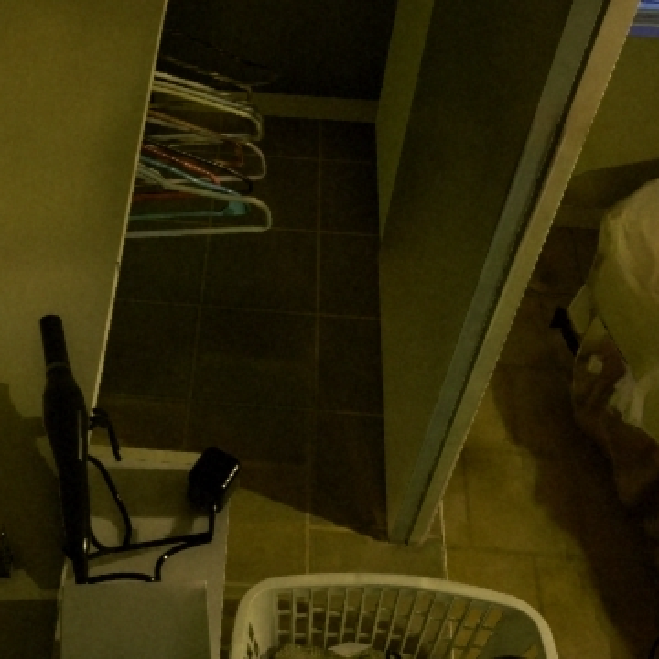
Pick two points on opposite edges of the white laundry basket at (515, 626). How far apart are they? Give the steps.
Real size ~ 56.6 cm
Opposite edges: (236, 615), (541, 615)
Size in the image = 541 - 236 = 305 px
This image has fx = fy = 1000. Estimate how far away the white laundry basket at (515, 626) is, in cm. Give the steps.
Distance = focal length * real size / size in the image = 1000 * 56.6 / 305 = 185.6 cm
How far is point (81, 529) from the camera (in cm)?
80.5
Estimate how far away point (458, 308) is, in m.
1.68
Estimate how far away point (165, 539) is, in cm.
87.8
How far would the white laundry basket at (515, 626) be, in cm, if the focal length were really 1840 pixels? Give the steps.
Distance = focal length * real size / size in the image = 1840 * 56.6 / 305 = 341.5 cm
